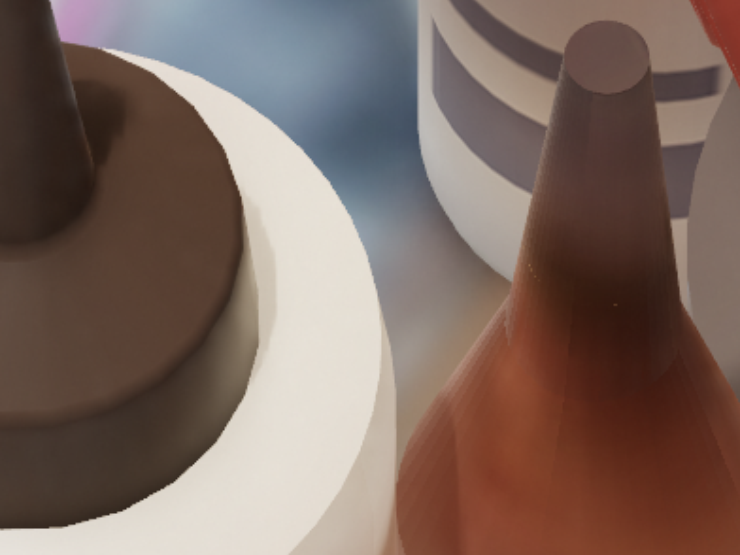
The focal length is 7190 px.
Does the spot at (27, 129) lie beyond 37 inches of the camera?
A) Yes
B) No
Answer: B)
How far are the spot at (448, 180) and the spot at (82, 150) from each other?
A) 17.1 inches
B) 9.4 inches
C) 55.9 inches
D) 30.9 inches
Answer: B)
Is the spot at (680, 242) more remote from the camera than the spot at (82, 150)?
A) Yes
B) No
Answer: A)
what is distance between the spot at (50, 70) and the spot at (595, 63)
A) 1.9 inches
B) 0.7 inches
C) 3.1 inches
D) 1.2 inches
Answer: A)
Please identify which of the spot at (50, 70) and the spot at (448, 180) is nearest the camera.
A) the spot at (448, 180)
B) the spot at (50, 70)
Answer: B)
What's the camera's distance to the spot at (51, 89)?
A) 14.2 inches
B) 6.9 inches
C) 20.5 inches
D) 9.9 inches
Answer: C)
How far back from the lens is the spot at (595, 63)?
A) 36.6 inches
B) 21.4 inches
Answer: B)
